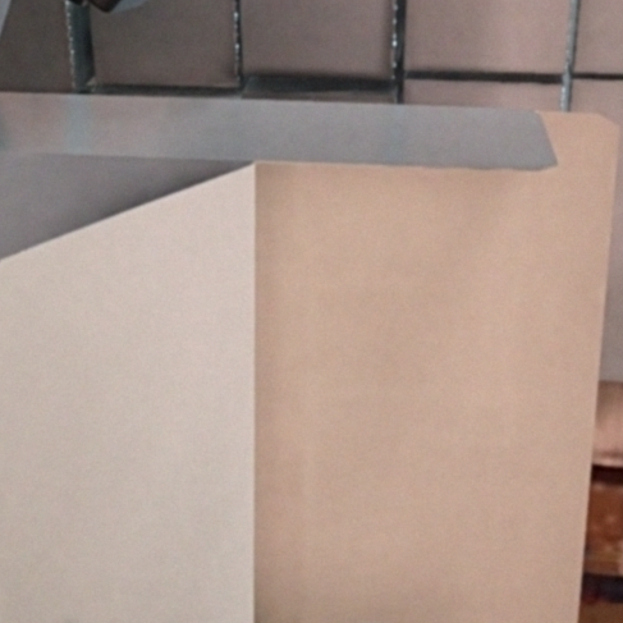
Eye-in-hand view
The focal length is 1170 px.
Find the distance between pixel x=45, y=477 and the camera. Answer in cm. 13.9 centimetres
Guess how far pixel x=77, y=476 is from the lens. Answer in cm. 14.5 centimetres
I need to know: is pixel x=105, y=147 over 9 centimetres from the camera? yes
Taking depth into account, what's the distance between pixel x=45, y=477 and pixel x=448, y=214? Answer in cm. 12.3 centimetres
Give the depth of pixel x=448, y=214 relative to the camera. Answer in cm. 23.9 centimetres
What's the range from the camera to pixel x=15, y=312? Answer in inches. 5.1 inches
